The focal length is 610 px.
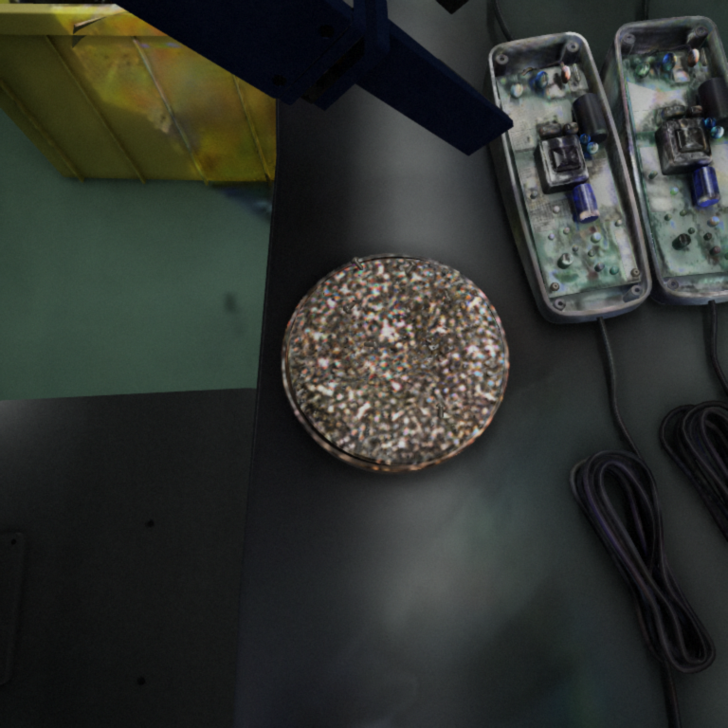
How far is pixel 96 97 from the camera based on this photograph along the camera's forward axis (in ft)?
3.551

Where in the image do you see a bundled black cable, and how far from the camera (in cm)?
[687, 634], 32.1 cm

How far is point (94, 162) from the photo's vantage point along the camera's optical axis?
4.194ft

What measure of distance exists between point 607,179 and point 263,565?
321 millimetres

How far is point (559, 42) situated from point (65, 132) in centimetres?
107.8

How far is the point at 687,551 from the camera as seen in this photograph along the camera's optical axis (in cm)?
34.8

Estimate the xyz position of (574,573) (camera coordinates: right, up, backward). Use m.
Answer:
(0.120, -0.120, -0.347)

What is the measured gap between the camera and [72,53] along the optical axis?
0.985 meters

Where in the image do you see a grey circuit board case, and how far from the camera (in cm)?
[557,240], 38.4 cm

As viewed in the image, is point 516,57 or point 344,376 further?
point 516,57

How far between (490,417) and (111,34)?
0.901 meters

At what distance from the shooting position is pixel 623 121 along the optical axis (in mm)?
394

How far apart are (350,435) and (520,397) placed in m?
0.113

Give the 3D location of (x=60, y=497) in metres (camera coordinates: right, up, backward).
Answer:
(-0.386, -0.169, -0.773)

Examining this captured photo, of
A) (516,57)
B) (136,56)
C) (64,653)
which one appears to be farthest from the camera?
(136,56)

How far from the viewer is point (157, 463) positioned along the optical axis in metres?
0.781

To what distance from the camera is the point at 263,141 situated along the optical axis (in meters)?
1.180

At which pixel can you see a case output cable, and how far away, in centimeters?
(627, 434), 36.1 centimeters

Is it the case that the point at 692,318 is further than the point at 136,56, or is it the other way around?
the point at 136,56

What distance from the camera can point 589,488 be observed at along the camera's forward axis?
13.35 inches
